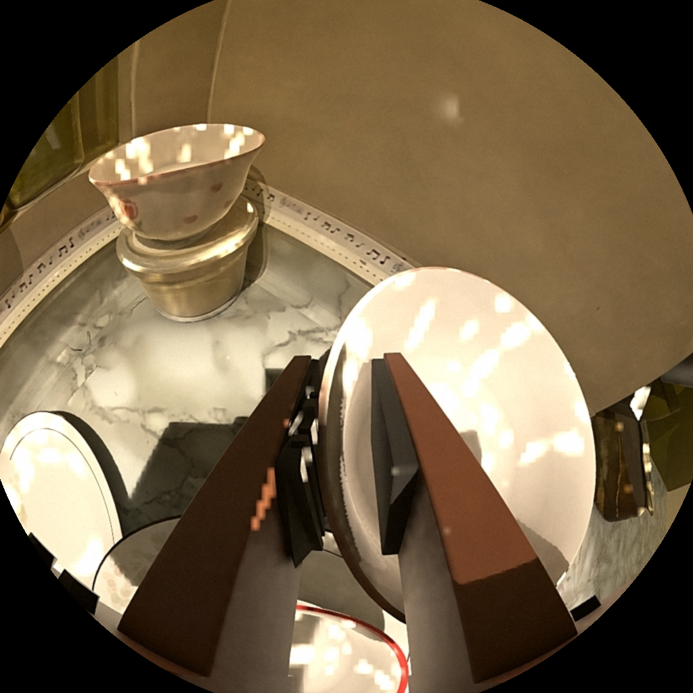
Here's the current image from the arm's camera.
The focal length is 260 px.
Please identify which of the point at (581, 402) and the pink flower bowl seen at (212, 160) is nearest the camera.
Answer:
the point at (581, 402)
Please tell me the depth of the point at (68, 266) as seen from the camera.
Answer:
10.8 centimetres
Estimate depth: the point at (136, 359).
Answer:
14.7 centimetres
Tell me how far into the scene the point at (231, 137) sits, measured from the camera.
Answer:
12.7 centimetres
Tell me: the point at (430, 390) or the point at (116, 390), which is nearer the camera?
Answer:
the point at (430, 390)
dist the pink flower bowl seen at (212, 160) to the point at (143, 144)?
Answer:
5.8 centimetres
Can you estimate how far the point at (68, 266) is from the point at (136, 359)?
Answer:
10.4 centimetres
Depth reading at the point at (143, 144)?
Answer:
9.9 centimetres
